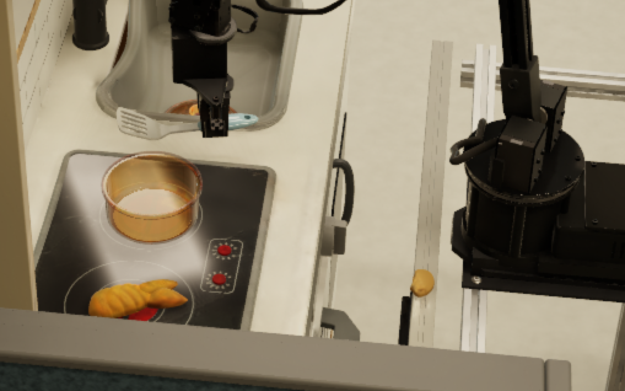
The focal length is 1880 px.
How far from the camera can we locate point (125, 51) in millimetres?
1845

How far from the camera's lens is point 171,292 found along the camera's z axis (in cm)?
158.0

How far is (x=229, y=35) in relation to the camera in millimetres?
1582

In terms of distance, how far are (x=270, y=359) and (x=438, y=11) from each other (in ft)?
5.409

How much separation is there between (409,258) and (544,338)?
21.3cm

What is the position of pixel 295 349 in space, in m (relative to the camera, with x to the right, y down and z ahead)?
(-0.012, 0.103, 1.261)

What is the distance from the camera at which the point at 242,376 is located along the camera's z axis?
48.91 inches

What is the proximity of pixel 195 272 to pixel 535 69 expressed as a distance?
0.346 meters

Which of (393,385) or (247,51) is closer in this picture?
(393,385)

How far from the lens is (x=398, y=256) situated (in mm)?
2426

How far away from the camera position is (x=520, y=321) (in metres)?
2.343

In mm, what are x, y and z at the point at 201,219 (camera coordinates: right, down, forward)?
(-98, 21, 1665)

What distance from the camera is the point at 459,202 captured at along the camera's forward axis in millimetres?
2510

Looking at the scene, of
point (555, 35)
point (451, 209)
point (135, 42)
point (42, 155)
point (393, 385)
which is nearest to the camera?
point (393, 385)

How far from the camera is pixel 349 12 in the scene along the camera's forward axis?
75.50 inches

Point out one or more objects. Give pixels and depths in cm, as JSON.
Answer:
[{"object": "orange toy", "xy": [163, 295], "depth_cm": 157.5}, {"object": "amber pot", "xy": [156, 194], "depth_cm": 168.4}, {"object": "grey spatula", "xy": [151, 127], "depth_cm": 165.2}]

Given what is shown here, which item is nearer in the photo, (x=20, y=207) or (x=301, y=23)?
(x=20, y=207)

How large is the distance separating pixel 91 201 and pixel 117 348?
17.26 inches
